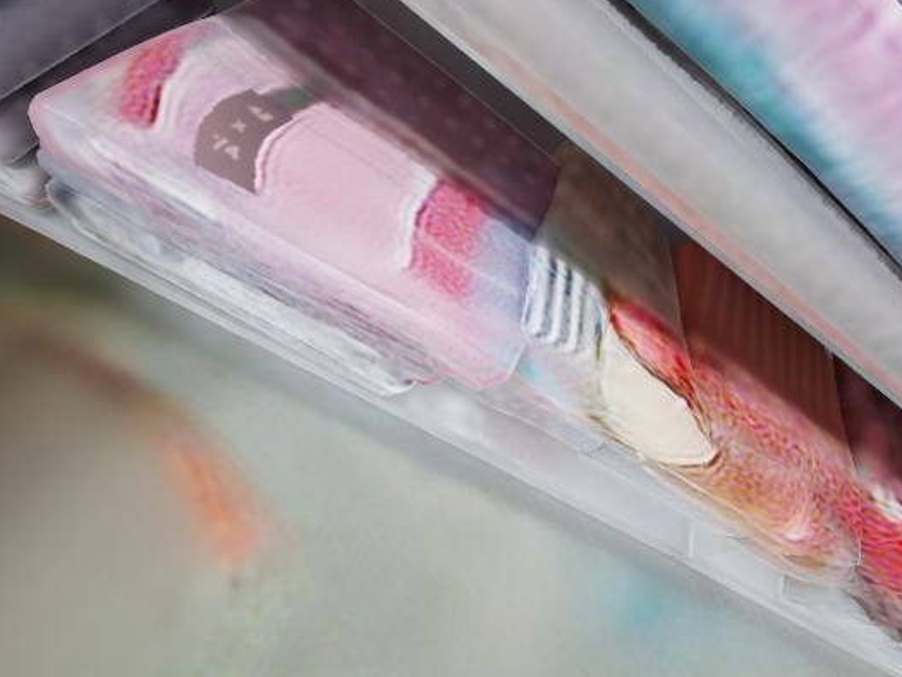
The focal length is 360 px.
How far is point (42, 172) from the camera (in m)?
0.268
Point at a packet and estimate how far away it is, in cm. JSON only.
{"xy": [598, 341], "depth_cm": 31.4}
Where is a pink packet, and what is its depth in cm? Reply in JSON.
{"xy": [406, 181], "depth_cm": 27.8}
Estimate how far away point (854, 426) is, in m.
0.470
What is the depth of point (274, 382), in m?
0.458
